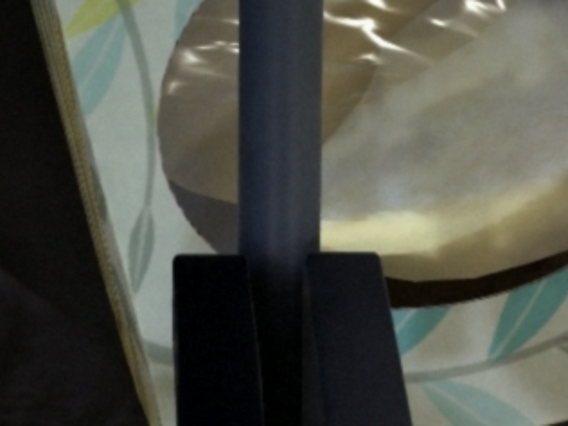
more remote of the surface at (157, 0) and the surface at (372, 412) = The surface at (157, 0).
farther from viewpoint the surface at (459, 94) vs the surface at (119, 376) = The surface at (119, 376).
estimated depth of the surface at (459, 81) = 10.0 in.
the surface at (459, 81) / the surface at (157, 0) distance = 2.4 in.
